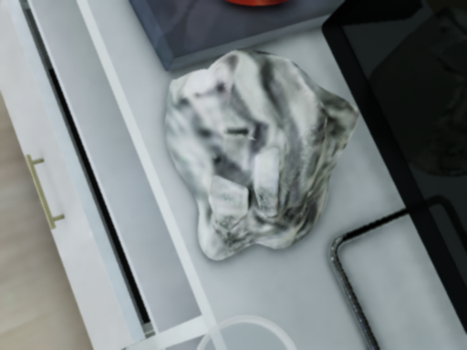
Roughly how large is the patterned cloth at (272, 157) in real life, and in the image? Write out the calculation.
True size ≈ 21.8 cm
Edge pixels: (236, 50), (300, 240)
Size in the image = √((300 − 236)² + (240 − 50)²) = 200 px
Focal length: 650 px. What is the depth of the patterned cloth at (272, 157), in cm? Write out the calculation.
Depth = focal length × true size / size in the image = 650 × 21.8 / 200 = 70.8 cm
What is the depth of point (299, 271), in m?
0.721
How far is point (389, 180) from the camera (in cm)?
80.7
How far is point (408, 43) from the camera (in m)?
0.686
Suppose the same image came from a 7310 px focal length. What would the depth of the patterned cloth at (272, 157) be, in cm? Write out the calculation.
Depth = focal length × true size / size in the image = 7310 × 21.8 / 200 = 796.8 cm
